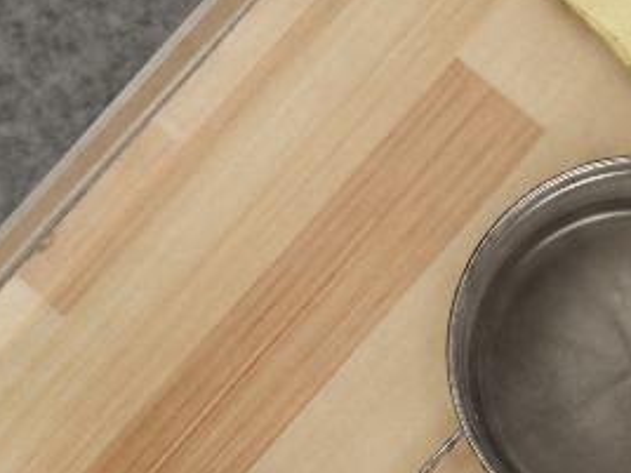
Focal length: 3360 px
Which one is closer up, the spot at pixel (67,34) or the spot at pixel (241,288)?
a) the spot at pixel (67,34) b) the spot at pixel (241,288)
b
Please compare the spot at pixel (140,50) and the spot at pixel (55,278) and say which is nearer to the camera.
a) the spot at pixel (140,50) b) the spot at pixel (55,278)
b
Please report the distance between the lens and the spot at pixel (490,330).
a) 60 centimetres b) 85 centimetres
b
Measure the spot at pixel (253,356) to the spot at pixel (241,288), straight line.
2 centimetres.
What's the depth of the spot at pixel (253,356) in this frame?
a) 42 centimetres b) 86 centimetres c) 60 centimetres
b
